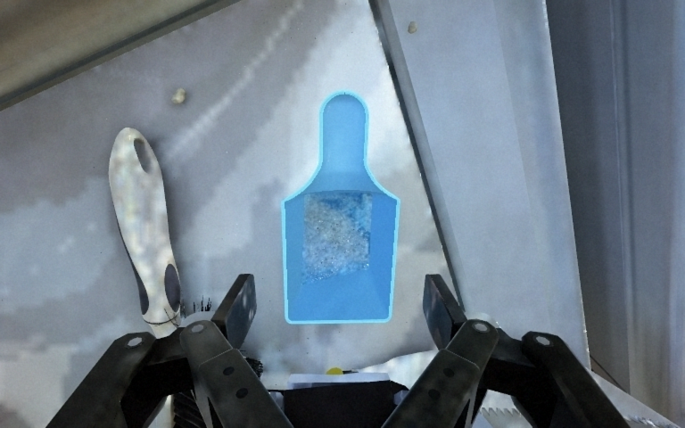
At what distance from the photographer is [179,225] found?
20.4 cm

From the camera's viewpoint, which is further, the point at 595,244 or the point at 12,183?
the point at 595,244

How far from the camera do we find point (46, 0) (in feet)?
0.492

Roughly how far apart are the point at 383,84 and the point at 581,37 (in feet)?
0.581

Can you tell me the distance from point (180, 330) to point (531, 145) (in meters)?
0.213

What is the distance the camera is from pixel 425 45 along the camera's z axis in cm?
17.3

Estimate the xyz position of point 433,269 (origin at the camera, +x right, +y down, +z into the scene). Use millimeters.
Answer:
(66, 40, 222)

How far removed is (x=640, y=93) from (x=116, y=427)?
318mm

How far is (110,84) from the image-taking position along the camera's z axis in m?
0.179

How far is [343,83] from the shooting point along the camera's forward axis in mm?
178

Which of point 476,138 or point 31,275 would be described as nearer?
point 476,138

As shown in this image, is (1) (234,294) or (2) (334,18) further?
(2) (334,18)

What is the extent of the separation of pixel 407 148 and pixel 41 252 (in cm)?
25.8

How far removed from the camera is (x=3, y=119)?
0.187 meters

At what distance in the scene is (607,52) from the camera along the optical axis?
215mm

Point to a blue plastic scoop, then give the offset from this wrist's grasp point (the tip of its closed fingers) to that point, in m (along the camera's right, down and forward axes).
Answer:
(349, 275), offset (0.006, 0.009, 0.043)

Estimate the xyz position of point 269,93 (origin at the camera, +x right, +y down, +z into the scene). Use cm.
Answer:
(-4.3, -7.1, 17.9)

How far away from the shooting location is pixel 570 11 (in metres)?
0.235
